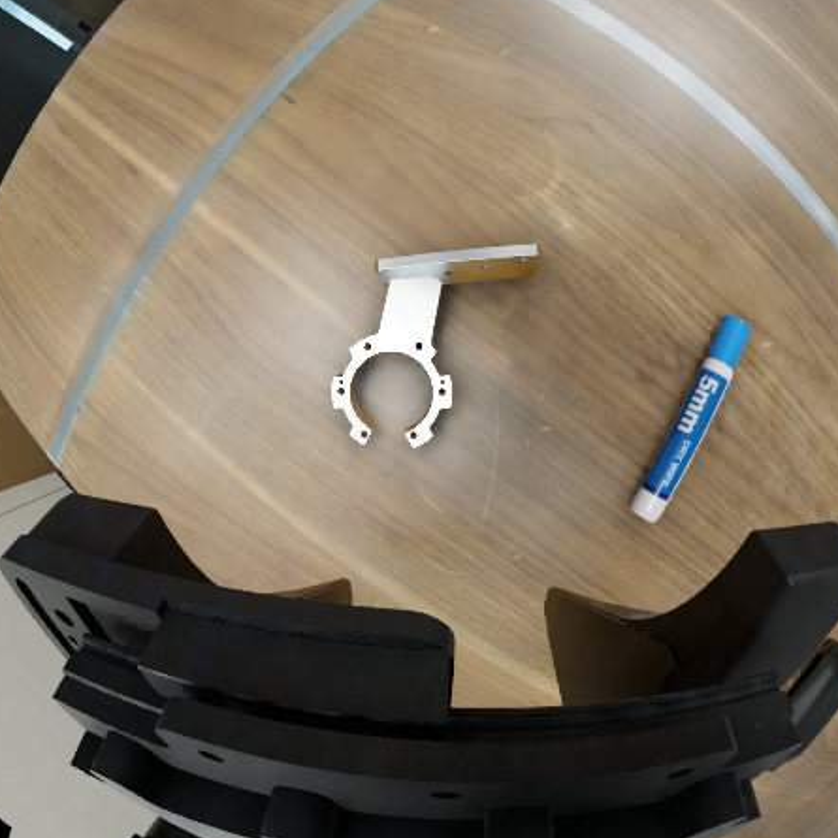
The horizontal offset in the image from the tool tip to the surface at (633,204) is 94 mm right.
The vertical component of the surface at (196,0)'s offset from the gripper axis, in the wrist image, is 297 mm up.
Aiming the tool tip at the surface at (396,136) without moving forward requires 33 mm left and 160 mm up.
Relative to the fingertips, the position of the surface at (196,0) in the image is higher.
